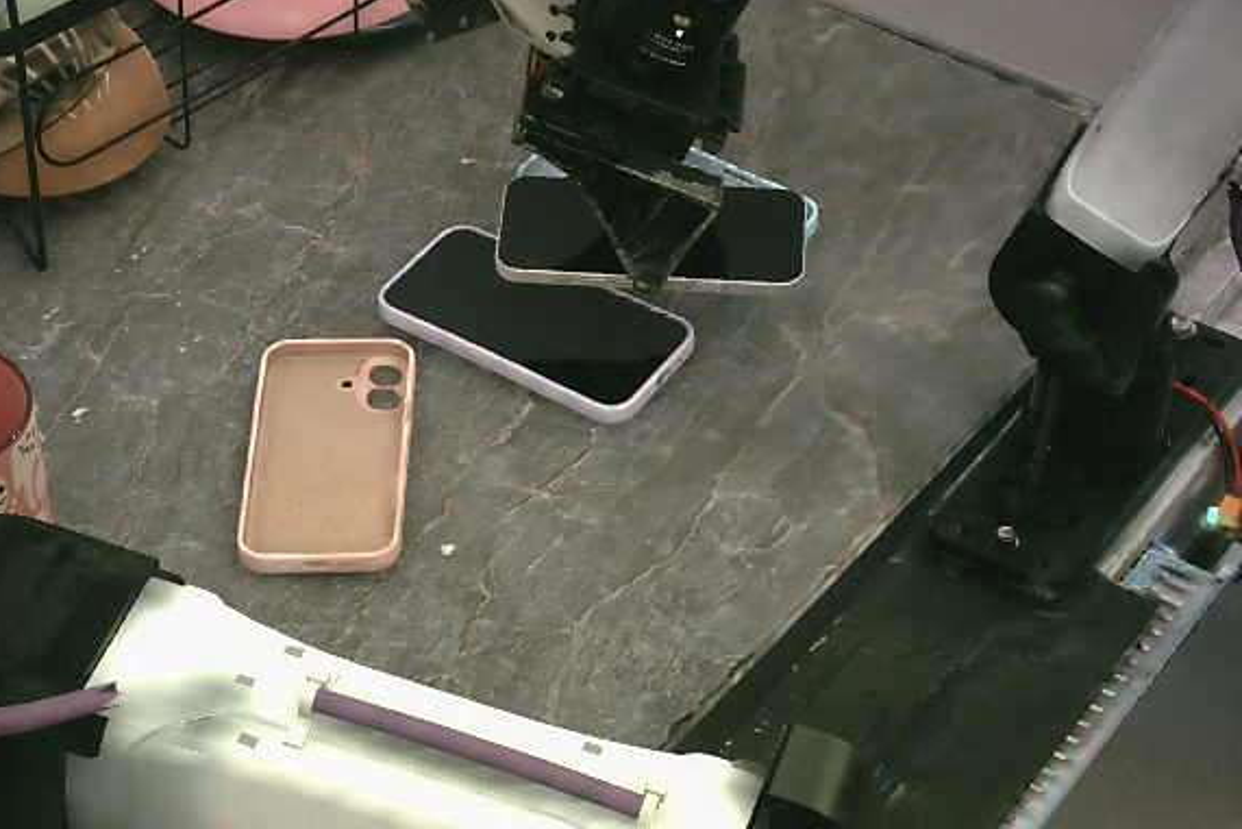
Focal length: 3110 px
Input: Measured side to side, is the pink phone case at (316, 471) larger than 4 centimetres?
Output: Yes.
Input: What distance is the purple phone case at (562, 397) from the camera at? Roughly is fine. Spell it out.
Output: One hundred fifty centimetres.
